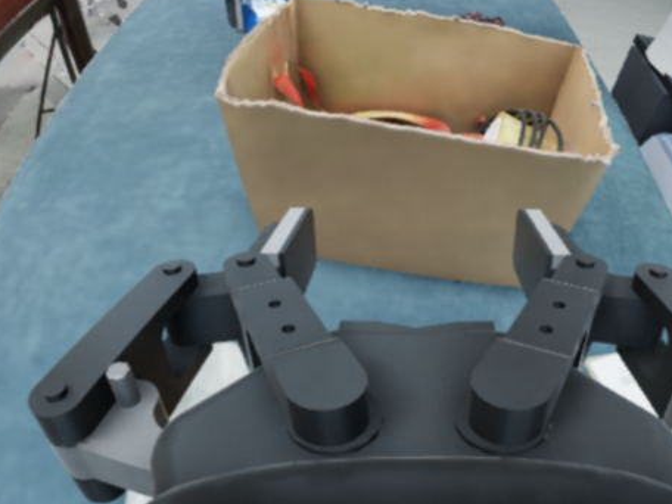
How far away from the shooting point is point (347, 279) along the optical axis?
368mm

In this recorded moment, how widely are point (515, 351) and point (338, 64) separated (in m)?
0.342

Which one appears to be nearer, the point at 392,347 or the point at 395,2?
the point at 392,347

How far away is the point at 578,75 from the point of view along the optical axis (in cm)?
29.5

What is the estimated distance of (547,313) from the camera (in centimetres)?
7.9

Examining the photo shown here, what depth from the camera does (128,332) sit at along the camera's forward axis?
0.090 meters

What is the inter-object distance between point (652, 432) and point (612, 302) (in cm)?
4.9

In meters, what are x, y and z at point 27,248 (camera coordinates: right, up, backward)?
(-0.293, -0.005, -0.384)

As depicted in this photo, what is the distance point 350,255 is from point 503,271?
11.9 cm

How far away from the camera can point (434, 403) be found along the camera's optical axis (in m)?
0.071

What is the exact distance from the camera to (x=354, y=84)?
14.87 inches

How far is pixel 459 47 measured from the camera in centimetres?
32.9

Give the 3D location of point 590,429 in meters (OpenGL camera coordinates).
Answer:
(0.037, -0.028, -0.060)

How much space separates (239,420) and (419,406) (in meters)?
0.028

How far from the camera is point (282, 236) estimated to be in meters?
0.133

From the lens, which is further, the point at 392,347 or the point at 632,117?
the point at 632,117

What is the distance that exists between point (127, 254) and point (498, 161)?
1.007 ft

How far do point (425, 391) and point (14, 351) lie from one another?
38.4 centimetres

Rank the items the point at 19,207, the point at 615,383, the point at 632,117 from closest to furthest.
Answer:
the point at 615,383 → the point at 19,207 → the point at 632,117

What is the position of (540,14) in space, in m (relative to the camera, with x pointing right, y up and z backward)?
(0.326, 0.390, -0.649)

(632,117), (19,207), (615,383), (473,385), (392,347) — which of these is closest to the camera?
(473,385)

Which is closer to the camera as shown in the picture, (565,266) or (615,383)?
(565,266)

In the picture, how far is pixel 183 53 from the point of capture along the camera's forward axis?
56.0 cm
